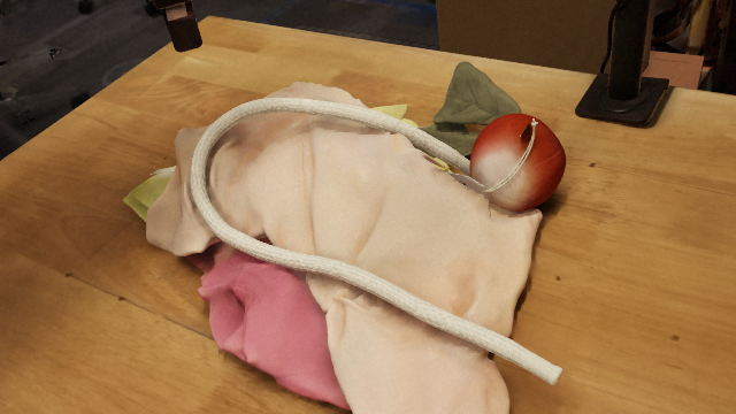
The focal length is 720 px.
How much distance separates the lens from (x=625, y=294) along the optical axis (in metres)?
0.53

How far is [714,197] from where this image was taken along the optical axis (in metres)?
0.59

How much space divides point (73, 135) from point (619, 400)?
0.64 metres

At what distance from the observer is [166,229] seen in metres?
0.63

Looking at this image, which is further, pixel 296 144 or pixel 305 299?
pixel 296 144

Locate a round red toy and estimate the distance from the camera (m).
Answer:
(508, 179), 0.560 m

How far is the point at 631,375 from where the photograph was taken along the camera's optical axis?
0.47 metres

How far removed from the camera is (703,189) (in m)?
0.60

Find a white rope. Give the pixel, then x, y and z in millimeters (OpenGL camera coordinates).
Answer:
(451,322), at (55, -76, -473)

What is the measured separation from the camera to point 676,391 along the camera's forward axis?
0.46 meters

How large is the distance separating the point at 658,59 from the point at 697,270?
93.0cm

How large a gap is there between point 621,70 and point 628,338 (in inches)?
11.27

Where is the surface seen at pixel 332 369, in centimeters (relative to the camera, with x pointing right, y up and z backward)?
(-2.4, -11.1, -49.1)

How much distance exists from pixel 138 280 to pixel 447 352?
0.940ft

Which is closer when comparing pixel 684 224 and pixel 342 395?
pixel 342 395

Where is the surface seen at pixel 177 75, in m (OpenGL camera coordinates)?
(-0.235, 0.162, -0.887)

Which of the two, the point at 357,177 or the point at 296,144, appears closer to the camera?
the point at 357,177

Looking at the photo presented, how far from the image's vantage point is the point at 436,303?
20.06 inches

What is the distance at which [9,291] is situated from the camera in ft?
2.05
